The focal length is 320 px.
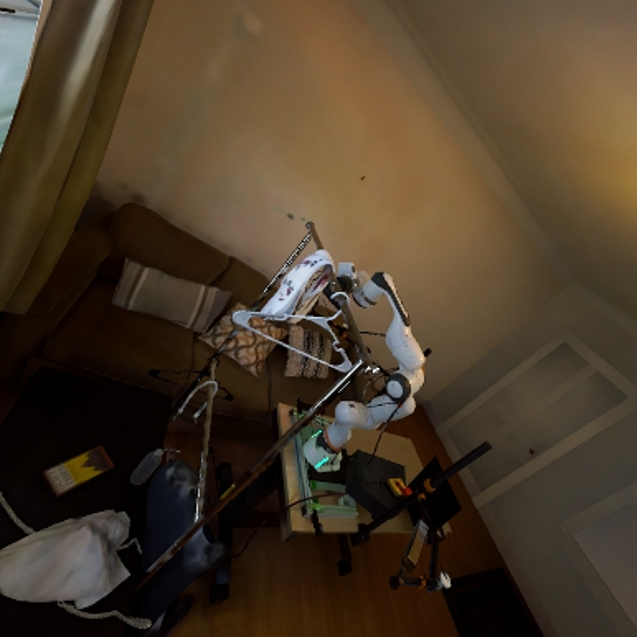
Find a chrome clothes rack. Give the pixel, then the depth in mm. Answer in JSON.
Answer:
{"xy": [200, 519], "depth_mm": 993}

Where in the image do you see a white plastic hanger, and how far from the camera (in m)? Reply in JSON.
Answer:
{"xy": [241, 316], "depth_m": 0.854}

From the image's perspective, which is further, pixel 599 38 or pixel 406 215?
pixel 406 215

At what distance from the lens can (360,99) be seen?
205.4cm

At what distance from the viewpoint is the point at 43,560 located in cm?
106.6

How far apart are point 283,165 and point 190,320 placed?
1.25 m

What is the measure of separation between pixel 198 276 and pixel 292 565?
1.90 meters

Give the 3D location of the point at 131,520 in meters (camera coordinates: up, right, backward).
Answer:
(-0.747, -0.685, -1.296)

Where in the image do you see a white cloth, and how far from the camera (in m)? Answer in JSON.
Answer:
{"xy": [25, 570], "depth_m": 1.036}

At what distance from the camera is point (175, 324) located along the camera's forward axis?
2145mm

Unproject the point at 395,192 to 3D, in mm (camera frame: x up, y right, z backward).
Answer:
(1058, 652, -2516)

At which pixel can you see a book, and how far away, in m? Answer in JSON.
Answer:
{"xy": [60, 477], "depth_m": 1.246}

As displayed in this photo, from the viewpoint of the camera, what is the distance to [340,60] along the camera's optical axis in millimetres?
1900

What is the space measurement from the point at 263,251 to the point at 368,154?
44.63 inches

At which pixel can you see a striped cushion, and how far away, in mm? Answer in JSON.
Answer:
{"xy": [197, 306], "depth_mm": 2123}

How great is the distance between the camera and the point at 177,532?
1.14 m

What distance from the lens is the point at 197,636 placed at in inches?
60.78

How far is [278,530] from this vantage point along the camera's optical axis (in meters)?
2.09

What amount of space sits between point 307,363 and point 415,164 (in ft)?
5.87

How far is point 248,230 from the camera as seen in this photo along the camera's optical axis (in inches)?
99.08

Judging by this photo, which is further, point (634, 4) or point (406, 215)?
point (406, 215)

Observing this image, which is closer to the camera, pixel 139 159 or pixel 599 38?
pixel 599 38
